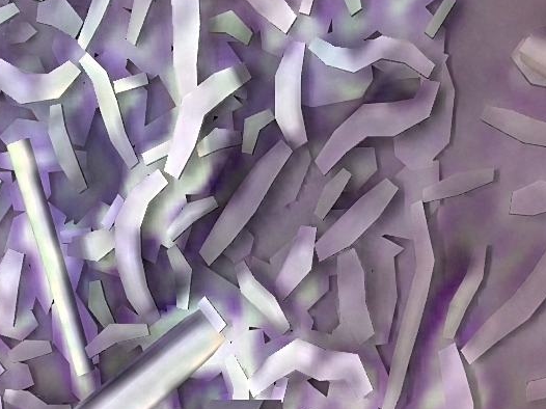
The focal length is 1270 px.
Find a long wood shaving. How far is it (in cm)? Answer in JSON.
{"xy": [33, 192], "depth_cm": 25.5}
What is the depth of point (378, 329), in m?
0.24
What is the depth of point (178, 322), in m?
0.26
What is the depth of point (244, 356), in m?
0.25
